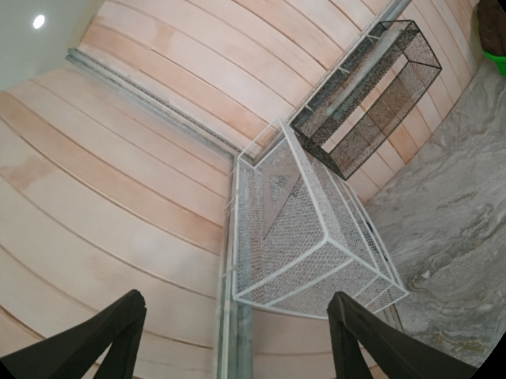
to reach the white wire rack at <322, 219> do the jaws go right?
yes
Determine if the clear set square at <290, 186> is positioned left of the end effector.
no
For the black wire basket at <302, 138>, what's the left/right correction for the gripper?
right by 5.0 in
Along the gripper's pointing direction, would the clear set square at <290, 186> lie beyond a 5 in advance?
yes
To center the point at <123, 150> on the gripper's axis, what sideways and vertical motion is required?
left by 7.5 in / up by 0.7 in
The point at <90, 269> sits on which side of the fingers, left or right?
left
How much more must the gripper move forward for its fingers to be level with the point at <90, 269>?
roughly 2.4 in
